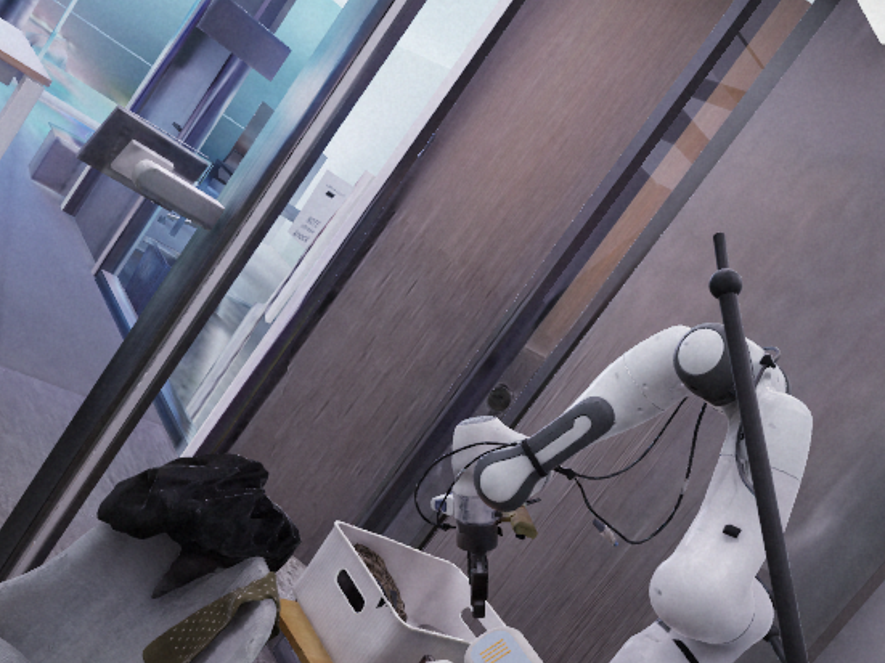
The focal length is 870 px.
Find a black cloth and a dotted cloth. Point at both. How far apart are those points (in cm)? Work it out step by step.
Black cloth: at (228, 532), depth ≈ 132.1 cm
Dotted cloth: at (191, 631), depth ≈ 131.3 cm
Difference in the image plane ≈ 15.8 cm
Depth difference = 132.1 - 131.3 = 0.8 cm
Distance = sqrt(difference in the image plane^2 + depth difference^2) = sqrt(15.8^2 + 0.8^2) = 15.8 cm
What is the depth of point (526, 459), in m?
1.378
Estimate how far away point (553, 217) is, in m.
3.200
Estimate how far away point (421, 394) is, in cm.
332.0
